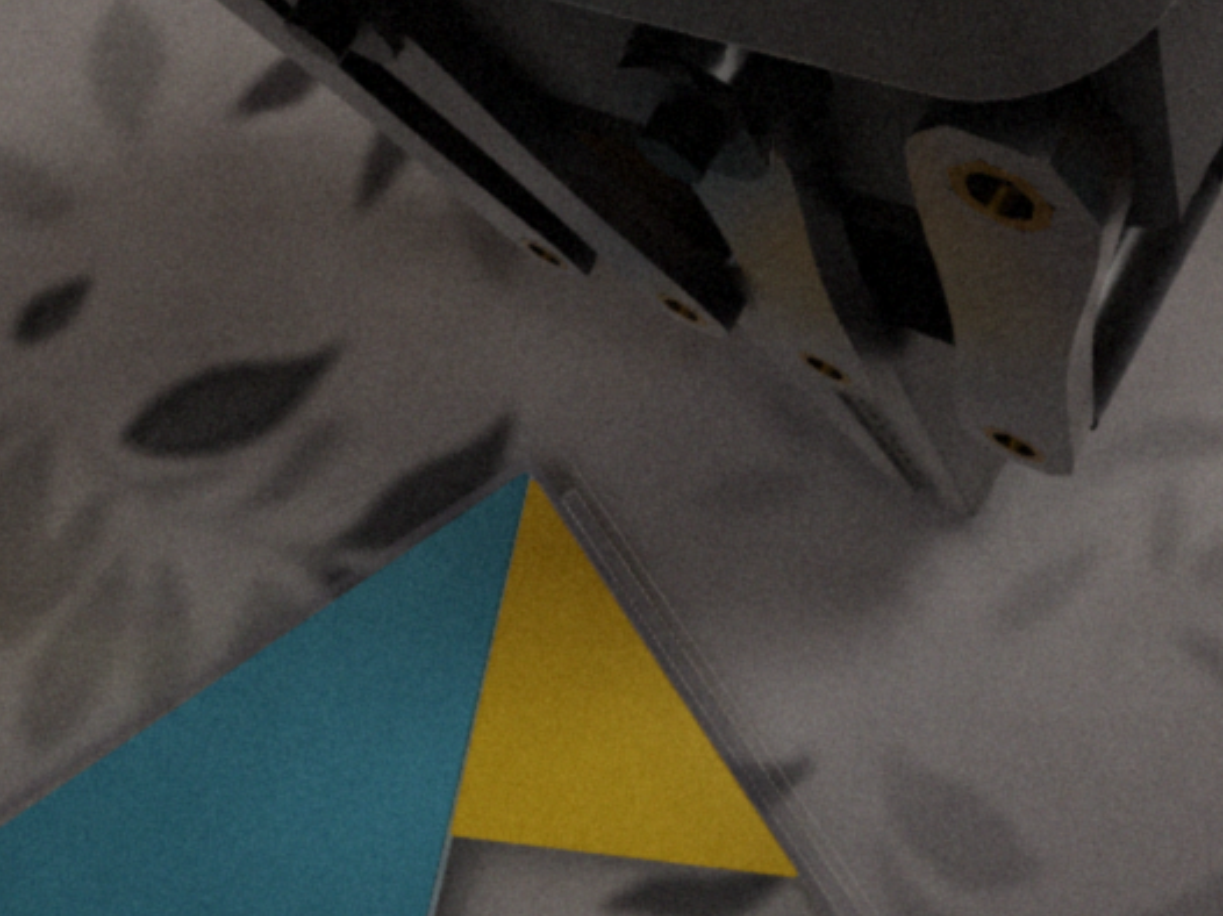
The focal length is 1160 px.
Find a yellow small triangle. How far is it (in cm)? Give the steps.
Position in the image: (573, 782)
Edge pixels: (453, 819), (666, 676)
Apparent size = √((666 − 453)² + (819 − 676)²) = 257 px
Actual size ≈ 3.5 cm
Distance = focal length × actual size ÷ apparent size = 1160 × 3.5 ÷ 257 = 15.8 cm
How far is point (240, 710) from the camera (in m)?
0.162
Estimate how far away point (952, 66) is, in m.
0.043
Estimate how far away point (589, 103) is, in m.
0.091
